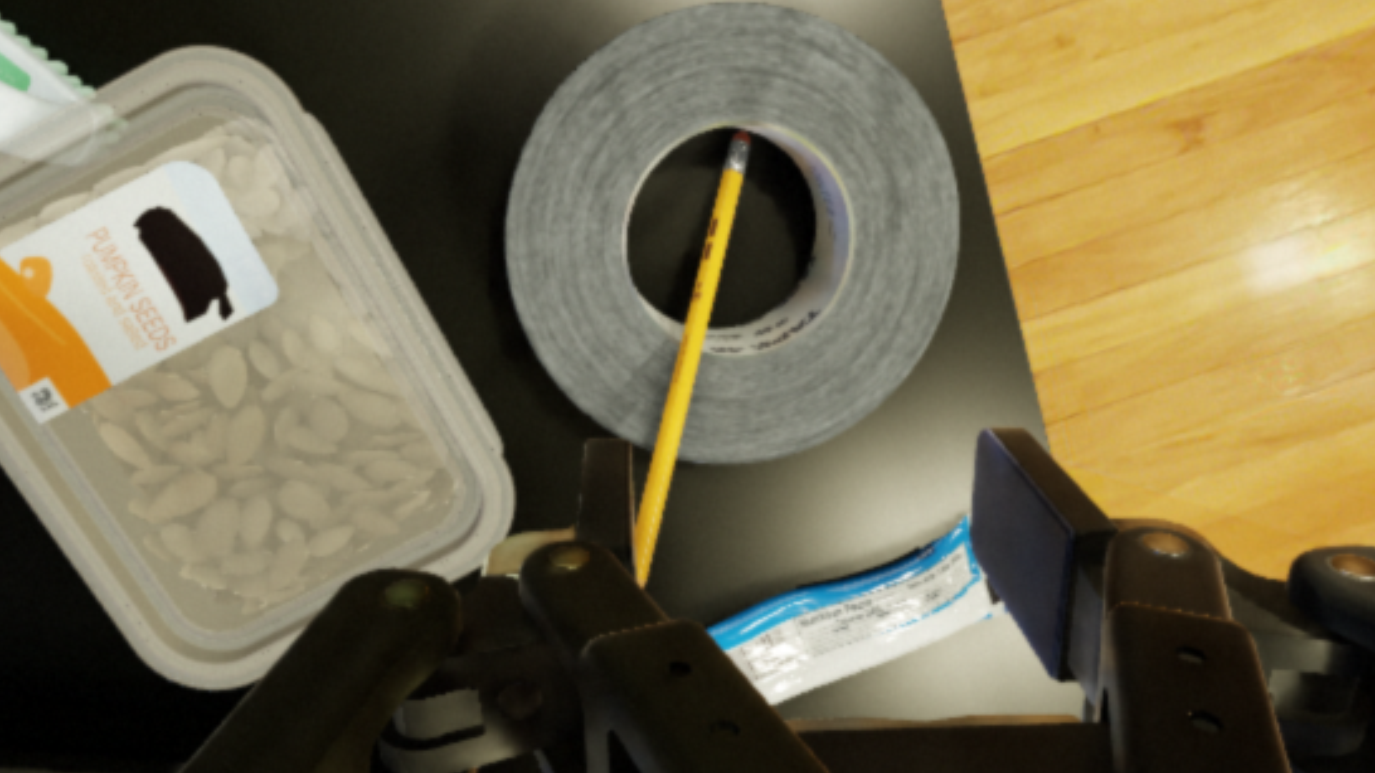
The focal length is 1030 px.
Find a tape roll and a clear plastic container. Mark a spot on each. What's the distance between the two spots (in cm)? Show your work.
Tape roll: pixel (766, 381), depth ≈ 36.2 cm
Clear plastic container: pixel (112, 268), depth ≈ 32.0 cm
Gap in the image plane ≈ 21.1 cm
Depth gap = 36.2 - 32.0 = 4.2 cm
Straight-line distance = sqrt(gap in the image plane^2 + depth gap^2) = sqrt(21.1^2 + 4.2^2) = 21.5 cm
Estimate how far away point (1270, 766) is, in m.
0.079
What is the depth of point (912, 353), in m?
0.364
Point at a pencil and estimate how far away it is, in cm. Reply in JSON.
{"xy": [688, 361], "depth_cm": 34.9}
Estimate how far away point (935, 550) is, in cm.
42.6
